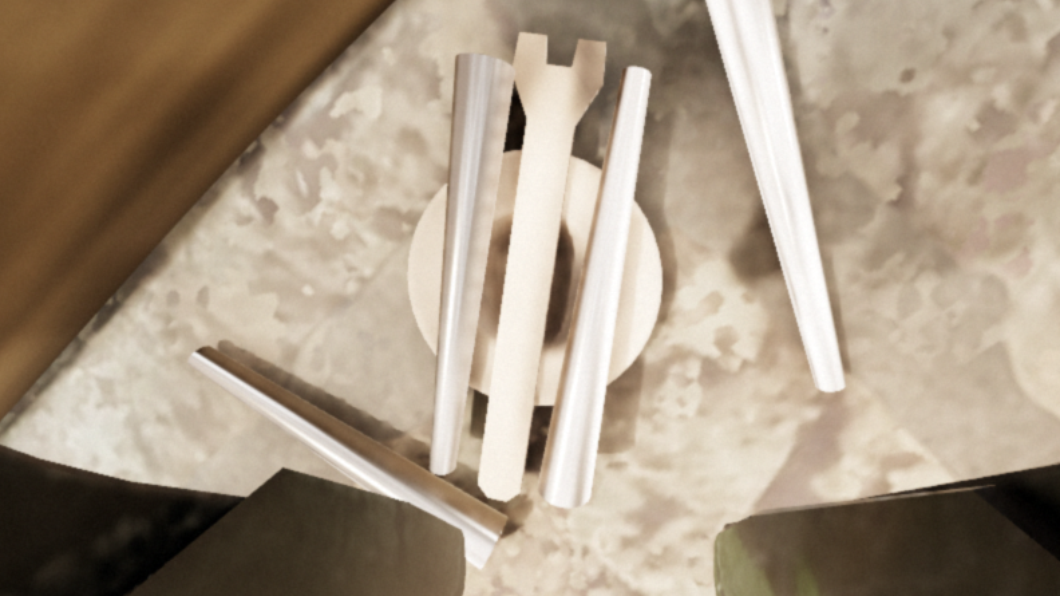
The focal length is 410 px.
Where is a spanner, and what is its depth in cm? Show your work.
Position in the image: (549, 107)
Opposite edges: (520, 492), (558, 65)
Span in the image = √((558 - 520)² + (492 - 65)²) = 429 px
Real span ≈ 16.7 cm
Distance from the camera = focal length · real span / span in the image = 410 · 16.7 / 429 = 16.0 cm
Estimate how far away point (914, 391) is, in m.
0.161
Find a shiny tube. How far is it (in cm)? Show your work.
Position in the image: (584, 411)
Opposite edges: (561, 507), (627, 67)
Span in the image = √((627 - 561)² + (507 - 67)²) = 445 px
Real span ≈ 15.7 cm
Distance from the camera = focal length · real span / span in the image = 410 · 15.7 / 445 = 14.5 cm
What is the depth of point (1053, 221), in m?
0.149
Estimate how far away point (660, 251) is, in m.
0.165
